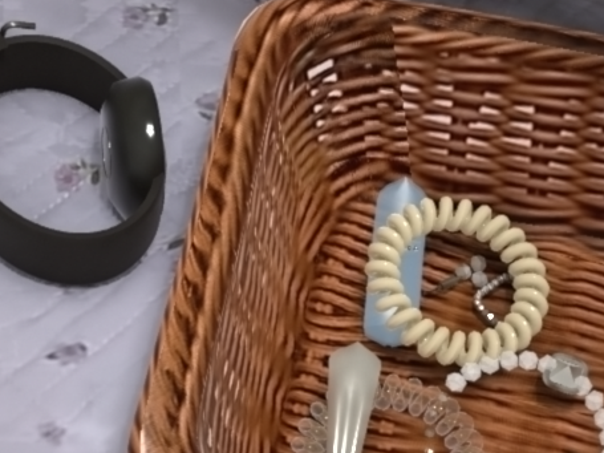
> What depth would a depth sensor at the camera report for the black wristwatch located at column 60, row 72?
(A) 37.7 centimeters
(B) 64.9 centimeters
B
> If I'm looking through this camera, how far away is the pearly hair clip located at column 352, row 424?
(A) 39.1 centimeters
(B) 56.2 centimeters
B
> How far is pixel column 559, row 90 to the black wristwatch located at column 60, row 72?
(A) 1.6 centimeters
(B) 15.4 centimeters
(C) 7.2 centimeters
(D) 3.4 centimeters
B
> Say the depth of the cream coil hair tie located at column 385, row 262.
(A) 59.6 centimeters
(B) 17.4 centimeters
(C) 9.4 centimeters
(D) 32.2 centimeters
A
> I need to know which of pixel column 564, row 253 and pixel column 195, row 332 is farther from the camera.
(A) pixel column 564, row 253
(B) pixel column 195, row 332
A
